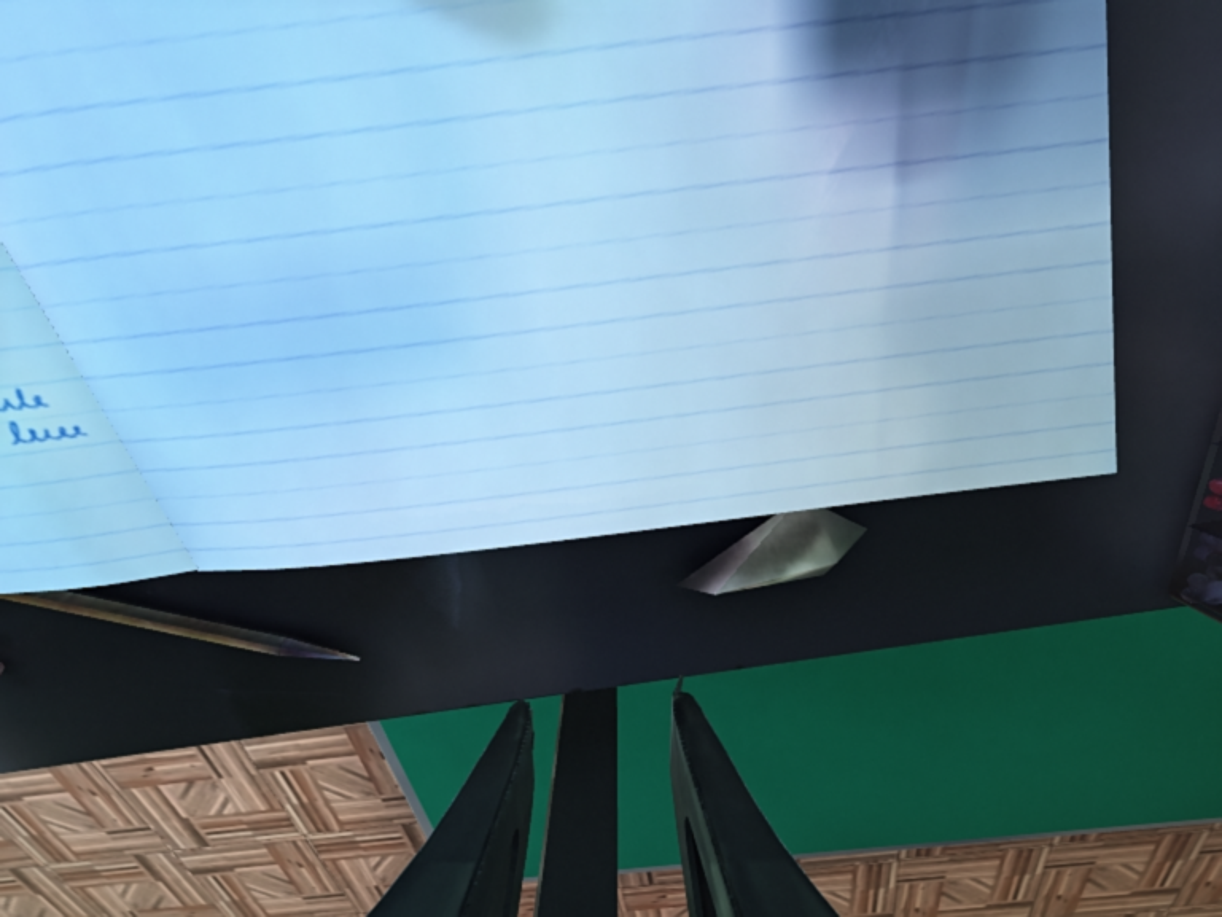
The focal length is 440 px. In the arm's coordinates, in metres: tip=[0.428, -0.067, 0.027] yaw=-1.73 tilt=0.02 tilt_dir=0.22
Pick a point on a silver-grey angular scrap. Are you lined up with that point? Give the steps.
Silver-grey angular scrap: at (805, 550)
Spot straight below the gripper: (607, 541)
Gap right in the picture ~ 0.064 m
Gap up in the picture ~ 0.005 m (as if seen from straight overhead; perspective puts the point's pixel below the landing spot)
Picture right, in the arm's axes = (cos(yaw), sin(yaw)) = (cos(-1.73), sin(-1.73)) = (-0.159, -0.987)
Picture up, in the arm's axes = (-sin(yaw), cos(yaw)) = (0.987, -0.159)
Move = gap right * picture right + gap up * picture up = 0.064 * (-0.159, -0.987) + 0.005 * (0.987, -0.159) = (-0.005, -0.064) m
Goal = tip + move = (0.428, -0.067) + (-0.005, -0.064) = (0.423, -0.131) m
Distance to move = sqrt((-0.005)**2 + (-0.064)**2) = 0.064 m
Lined up (within 0.02 m)? 0.064 >= 0.02, so no
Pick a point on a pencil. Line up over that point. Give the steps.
Pencil: at (241, 637)
Spot straight below the gripper: (607, 541)
Gap right in the picture ~ -0.137 m
Gap up in the picture ~ -0.037 m
Picture right, in the arm's axes = (cos(yaw), sin(yaw)) = (cos(-1.73), sin(-1.73)) = (-0.159, -0.987)
Picture up, in the arm's axes = (-sin(yaw), cos(yaw)) = (0.987, -0.159)
Move = gap right * picture right + gap up * picture up = -0.137 * (-0.159, -0.987) + (-0.037) * (0.987, -0.159) = (-0.015, 0.141) m
Goal = tip + move = (0.428, -0.067) + (-0.015, 0.141) = (0.413, 0.074) m
Distance to move = sqrt((-0.015)**2 + 0.141**2) = 0.142 m
Already lined up (within 0.02 m)? 0.142 >= 0.02, so no
